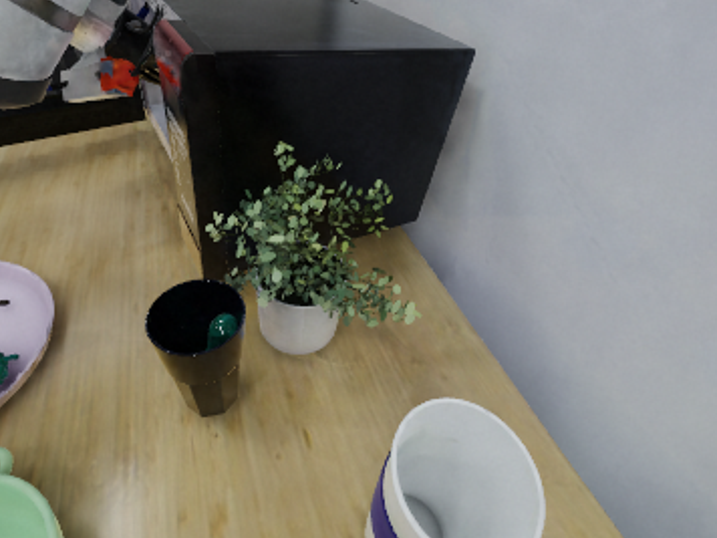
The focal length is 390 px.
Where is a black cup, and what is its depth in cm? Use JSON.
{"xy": [180, 349], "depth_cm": 36.6}
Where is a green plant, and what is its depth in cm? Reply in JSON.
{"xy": [295, 307], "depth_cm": 38.4}
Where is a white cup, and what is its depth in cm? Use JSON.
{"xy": [427, 510], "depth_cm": 34.1}
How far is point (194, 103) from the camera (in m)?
0.332
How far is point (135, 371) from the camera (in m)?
0.409
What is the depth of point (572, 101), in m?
0.396
